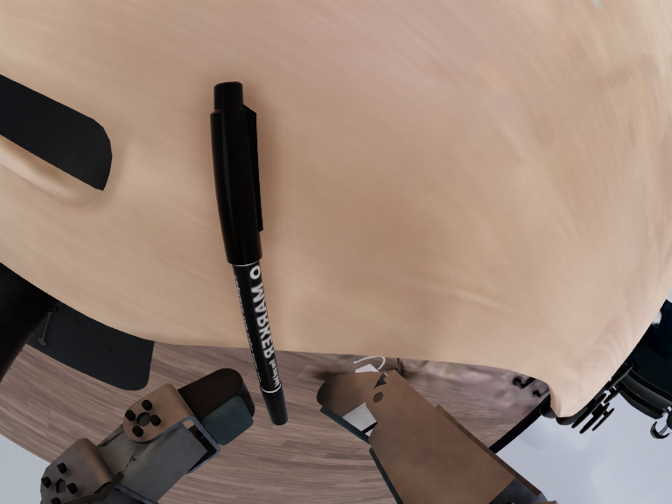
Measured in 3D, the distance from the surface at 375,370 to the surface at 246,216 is 130.8 cm.
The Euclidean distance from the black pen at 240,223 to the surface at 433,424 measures 7.4 cm.
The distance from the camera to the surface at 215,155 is 7.0 cm.
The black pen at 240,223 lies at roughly 7.8 cm from the camera.
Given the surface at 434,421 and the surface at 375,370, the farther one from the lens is the surface at 375,370.
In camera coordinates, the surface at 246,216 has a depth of 7.8 cm.
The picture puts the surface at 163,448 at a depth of 7.5 cm.
